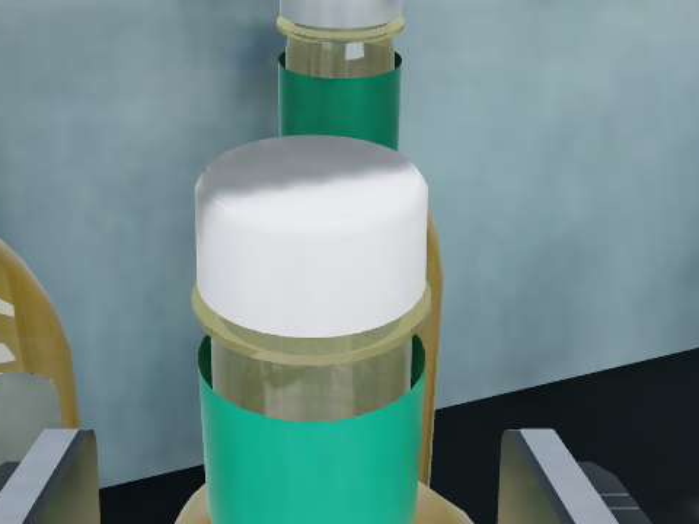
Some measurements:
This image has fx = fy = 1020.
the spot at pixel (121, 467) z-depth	36.9 cm
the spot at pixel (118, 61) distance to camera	30.2 cm
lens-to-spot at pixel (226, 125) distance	32.5 cm
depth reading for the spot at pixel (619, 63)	37.3 cm
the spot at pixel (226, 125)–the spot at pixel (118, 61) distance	4.1 cm
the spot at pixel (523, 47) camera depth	35.4 cm
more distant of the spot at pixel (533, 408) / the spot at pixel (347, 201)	the spot at pixel (533, 408)
